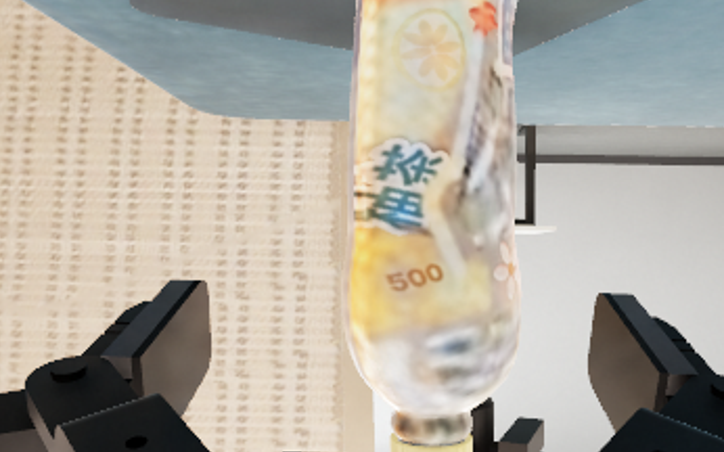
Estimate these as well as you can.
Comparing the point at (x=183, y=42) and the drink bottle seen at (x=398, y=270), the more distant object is the point at (x=183, y=42).
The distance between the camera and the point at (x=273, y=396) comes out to seventy-five centimetres.
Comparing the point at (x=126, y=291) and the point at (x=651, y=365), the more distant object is the point at (x=126, y=291).
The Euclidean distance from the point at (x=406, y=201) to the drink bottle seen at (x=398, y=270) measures two centimetres.
